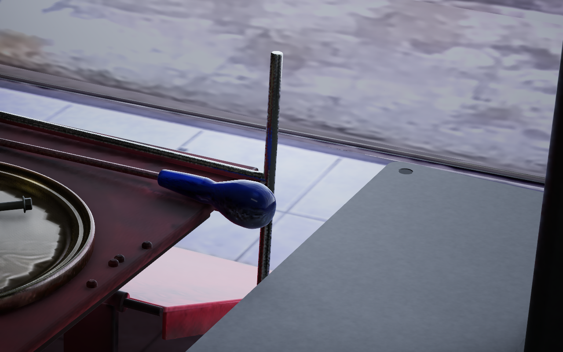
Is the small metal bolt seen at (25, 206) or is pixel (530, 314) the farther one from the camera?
The small metal bolt seen at (25, 206)
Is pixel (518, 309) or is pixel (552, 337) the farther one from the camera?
Pixel (518, 309)
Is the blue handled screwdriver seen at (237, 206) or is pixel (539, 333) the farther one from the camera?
The blue handled screwdriver seen at (237, 206)
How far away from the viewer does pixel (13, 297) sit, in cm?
About 105.2 centimeters
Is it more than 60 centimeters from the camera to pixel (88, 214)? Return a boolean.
True
